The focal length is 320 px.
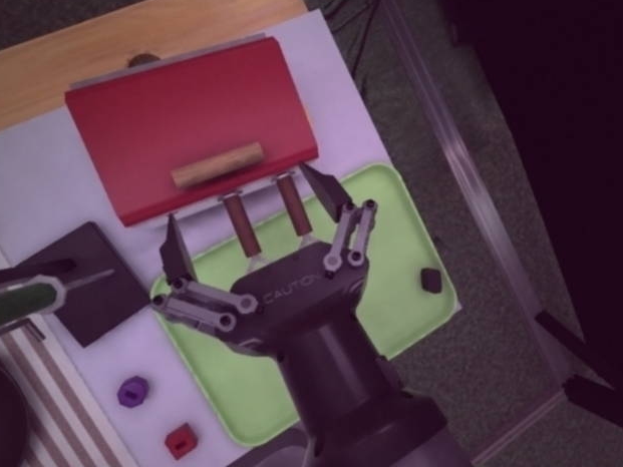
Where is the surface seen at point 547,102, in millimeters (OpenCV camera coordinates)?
(770, -428, 1065)

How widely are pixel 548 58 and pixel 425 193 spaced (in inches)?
20.72

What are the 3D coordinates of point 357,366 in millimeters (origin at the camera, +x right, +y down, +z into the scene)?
(20, 59, 143)

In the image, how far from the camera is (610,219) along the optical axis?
1038 millimetres

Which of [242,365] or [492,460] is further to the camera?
[492,460]

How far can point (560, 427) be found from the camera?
1.324 m

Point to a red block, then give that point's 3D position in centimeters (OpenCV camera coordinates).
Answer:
(181,447), at (-16.3, 26.8, 40.2)

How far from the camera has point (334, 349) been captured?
14.7 centimetres

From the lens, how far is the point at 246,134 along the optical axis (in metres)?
0.313

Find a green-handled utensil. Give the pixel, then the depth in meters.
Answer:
[40, 287], 0.224 meters

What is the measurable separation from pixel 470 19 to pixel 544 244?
35.20 inches

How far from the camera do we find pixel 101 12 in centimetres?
95.1

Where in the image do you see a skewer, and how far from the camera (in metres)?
(303, 225), 0.359 metres

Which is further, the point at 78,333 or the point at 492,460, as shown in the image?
the point at 492,460

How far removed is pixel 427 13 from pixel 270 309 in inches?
55.26

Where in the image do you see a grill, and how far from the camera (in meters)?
(162, 168), 0.296 meters

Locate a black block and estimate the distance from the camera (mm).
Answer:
(432,284), 466 mm

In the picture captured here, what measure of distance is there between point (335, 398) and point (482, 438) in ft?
4.807

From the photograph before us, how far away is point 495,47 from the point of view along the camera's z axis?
3.730ft

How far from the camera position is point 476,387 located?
123.5 centimetres

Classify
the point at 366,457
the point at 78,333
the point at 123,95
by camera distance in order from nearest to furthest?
the point at 366,457, the point at 123,95, the point at 78,333

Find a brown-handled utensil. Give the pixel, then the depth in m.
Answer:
(247, 242), 0.344 m

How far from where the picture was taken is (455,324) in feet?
3.991
